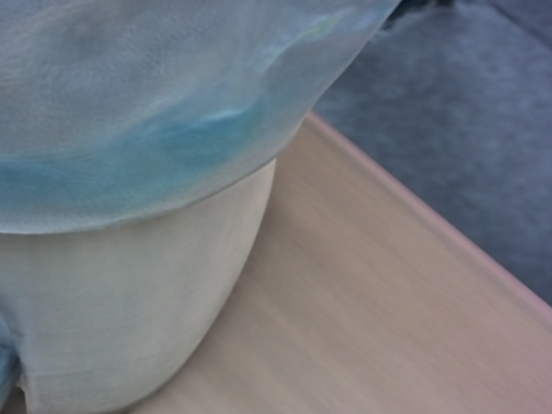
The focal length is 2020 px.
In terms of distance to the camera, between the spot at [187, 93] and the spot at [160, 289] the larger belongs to the spot at [160, 289].
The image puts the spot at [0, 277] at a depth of 22.9 inches.
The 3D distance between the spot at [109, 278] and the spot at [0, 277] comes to 1.2 inches.
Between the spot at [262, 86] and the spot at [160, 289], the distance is 3.3 inches.
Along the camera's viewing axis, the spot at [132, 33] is 19.8 inches out.
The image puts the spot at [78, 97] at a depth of 20.0 inches.
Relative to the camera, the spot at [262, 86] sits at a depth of 21.7 inches.
